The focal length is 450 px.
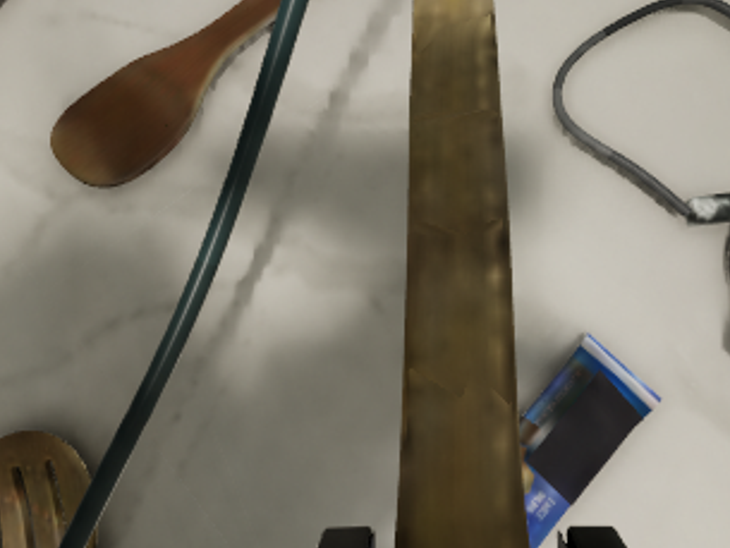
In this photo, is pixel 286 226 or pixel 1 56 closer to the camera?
pixel 286 226

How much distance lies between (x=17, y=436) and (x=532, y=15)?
0.363 m

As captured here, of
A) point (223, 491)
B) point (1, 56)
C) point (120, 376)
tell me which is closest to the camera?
point (223, 491)

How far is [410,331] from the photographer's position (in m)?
0.083

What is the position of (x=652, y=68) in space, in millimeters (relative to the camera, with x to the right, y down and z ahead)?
(189, -130, 263)

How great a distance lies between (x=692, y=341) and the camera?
21.9cm

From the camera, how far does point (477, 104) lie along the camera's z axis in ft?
0.354

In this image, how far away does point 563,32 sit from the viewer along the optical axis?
0.276 meters

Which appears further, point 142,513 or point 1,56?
point 1,56

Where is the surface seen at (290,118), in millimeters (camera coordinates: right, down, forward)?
(-34, -90, 280)

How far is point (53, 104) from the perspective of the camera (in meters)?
0.298

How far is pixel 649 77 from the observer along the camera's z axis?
26.1 centimetres

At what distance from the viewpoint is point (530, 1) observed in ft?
0.931

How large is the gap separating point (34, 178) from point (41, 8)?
0.366 ft

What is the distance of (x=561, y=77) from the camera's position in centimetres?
26.0

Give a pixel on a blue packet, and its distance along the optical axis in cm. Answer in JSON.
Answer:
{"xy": [573, 458], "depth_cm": 20.1}

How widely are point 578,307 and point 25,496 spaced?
0.953 feet

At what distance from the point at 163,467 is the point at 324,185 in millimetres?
166
